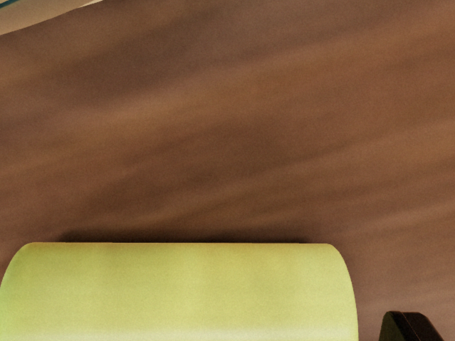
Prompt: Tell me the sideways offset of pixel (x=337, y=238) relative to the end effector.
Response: right 3.3 centimetres

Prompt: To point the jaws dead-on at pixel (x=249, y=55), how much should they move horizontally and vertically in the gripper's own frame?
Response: right 1.2 centimetres, up 4.9 centimetres

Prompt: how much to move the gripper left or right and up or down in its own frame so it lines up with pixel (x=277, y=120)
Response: right 1.8 centimetres, up 3.8 centimetres

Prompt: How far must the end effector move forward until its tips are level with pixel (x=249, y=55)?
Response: 1.5 centimetres

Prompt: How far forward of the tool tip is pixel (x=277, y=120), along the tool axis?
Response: 1.5 centimetres

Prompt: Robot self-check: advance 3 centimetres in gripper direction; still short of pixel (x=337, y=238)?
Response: no

